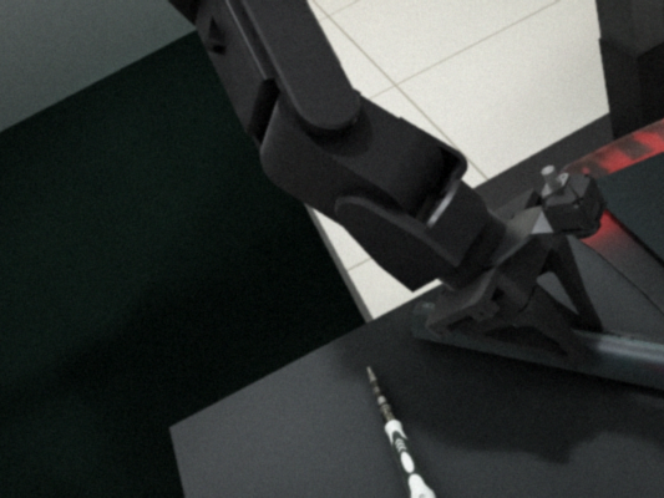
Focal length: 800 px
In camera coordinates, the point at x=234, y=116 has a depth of 1023 mm.
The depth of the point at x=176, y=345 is 1202 mm.
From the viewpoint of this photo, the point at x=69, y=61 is 1008 mm away.
